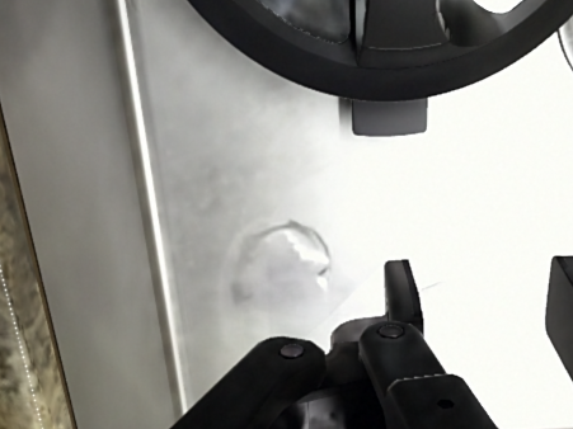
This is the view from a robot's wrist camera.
Estimate depth: point (x=324, y=375). (Unit: inches) Answer in JSON. -> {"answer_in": 4.5}
Camera-to-point (x=242, y=207) range in inches? Answer in JSON. -> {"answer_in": 14.5}
what is distance of point (x=365, y=56) to the camera
(Unit: inches) Answer in JSON. -> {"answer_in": 11.2}
Out of point (x=111, y=155) and point (x=277, y=406), which one is the farther away? Answer in JSON. -> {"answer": "point (x=111, y=155)"}
Judging from the image, how far is point (x=365, y=56) from point (x=242, y=207) in inches? Answer in JSON. -> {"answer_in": 4.7}
Give the range difference of point (x=122, y=286) relative to point (x=48, y=423). (Unit: inches) Answer in JSON. -> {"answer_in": 3.5}
Q: distance between point (x=48, y=423) and point (x=277, y=406) in inches? Answer in JSON. -> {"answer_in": 6.2}
